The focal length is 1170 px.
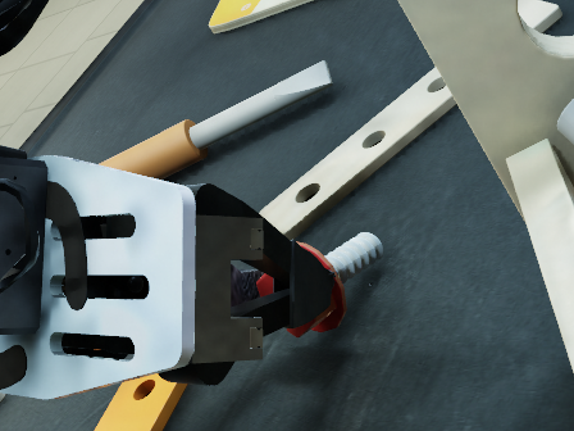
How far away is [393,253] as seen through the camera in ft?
1.398

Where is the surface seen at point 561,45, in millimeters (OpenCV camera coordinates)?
(68, -42, 288)

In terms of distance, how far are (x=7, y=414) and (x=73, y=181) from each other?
22.0cm

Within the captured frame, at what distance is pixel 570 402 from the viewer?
323 millimetres

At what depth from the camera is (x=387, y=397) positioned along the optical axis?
1.206ft

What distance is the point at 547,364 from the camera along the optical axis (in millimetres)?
339

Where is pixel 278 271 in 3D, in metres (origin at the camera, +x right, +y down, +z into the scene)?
(-0.003, 0.017, 0.358)

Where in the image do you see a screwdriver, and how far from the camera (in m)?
(154, 158), 0.572 m

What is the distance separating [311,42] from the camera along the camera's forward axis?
0.615 meters

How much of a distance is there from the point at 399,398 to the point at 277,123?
22.7 cm

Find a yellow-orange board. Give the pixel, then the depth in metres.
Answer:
[131, 409], 0.431 metres

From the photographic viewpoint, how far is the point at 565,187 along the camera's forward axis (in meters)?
0.274

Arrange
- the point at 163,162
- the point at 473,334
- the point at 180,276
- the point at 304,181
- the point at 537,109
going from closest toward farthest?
the point at 180,276
the point at 537,109
the point at 473,334
the point at 304,181
the point at 163,162

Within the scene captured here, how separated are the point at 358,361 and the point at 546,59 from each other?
142 millimetres

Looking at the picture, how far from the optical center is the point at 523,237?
0.391 metres

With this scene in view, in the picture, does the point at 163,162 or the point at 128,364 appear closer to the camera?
the point at 128,364

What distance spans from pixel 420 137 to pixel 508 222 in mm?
86

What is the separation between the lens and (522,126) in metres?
0.293

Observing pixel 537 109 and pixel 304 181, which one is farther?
pixel 304 181
